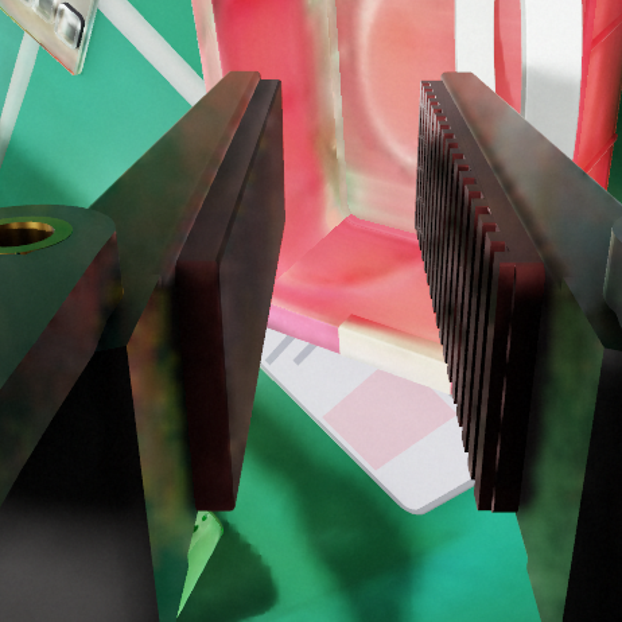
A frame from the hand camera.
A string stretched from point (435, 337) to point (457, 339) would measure 15.7 centimetres.
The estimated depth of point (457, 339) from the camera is 8.1 centimetres.
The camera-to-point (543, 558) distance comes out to 5.9 centimetres.
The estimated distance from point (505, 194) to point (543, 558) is 3.1 centimetres.
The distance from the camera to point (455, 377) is 8.2 centimetres.
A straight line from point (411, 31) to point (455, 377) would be 17.5 centimetres long.
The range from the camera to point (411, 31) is 23.7 centimetres.
